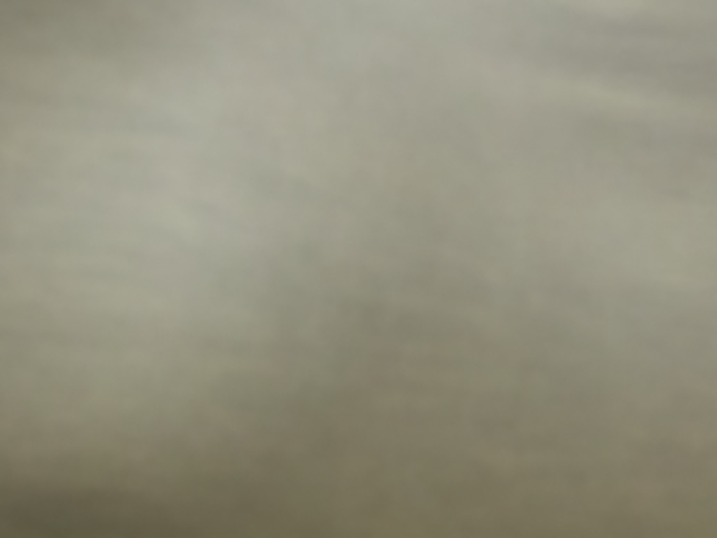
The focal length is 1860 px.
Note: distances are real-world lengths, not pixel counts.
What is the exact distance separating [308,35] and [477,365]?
0.040m

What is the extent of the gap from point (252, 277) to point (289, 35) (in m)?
0.027

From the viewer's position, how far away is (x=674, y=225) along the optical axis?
20.0 centimetres

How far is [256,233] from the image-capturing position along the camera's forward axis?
194 millimetres

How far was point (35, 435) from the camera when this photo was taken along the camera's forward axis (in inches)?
7.32

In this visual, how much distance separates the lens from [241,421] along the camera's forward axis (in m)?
0.189

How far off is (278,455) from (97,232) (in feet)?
0.098

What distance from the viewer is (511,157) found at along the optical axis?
0.200 meters

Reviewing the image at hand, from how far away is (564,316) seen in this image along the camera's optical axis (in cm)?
19.6

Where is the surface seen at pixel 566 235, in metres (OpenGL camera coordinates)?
(0.022, 0.004, -0.198)

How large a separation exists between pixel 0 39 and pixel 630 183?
69 millimetres

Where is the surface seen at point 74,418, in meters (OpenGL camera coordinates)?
(-0.029, -0.015, -0.187)

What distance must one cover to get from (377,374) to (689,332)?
3.3 centimetres

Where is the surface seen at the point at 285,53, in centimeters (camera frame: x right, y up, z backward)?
(-0.8, 2.3, -20.0)

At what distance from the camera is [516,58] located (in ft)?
0.665

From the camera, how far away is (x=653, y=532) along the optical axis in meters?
0.191

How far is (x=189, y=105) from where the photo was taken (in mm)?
197
